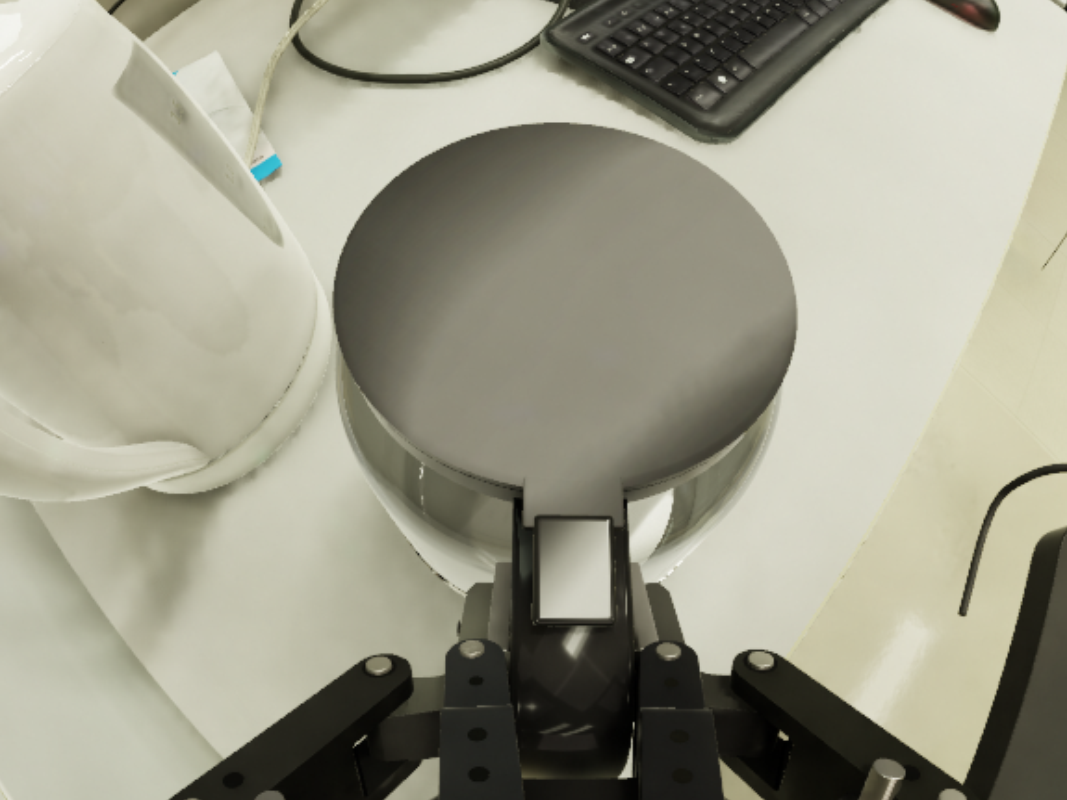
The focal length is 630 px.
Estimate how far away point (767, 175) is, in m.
0.359
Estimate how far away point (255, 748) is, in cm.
9.3
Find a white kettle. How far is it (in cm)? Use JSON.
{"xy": [173, 338], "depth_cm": 20.1}
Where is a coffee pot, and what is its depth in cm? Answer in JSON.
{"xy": [602, 301], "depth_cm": 14.6}
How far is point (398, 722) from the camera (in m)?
0.114
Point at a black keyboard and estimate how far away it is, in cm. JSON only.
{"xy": [659, 36], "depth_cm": 37.0}
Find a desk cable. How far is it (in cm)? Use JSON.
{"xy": [483, 67], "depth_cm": 37.6}
